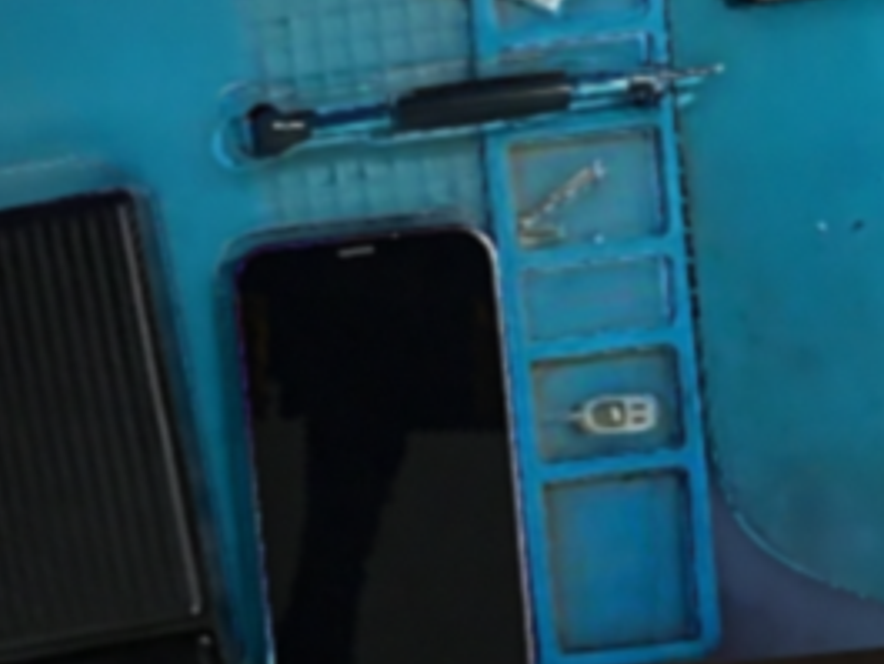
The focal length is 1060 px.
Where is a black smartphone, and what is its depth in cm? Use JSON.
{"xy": [395, 542], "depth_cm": 27.5}
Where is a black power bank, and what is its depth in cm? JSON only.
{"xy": [125, 568], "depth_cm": 26.1}
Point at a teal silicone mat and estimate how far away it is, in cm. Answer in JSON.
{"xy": [805, 128], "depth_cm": 27.0}
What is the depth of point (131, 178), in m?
0.277
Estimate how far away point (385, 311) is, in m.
0.269
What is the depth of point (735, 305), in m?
0.276
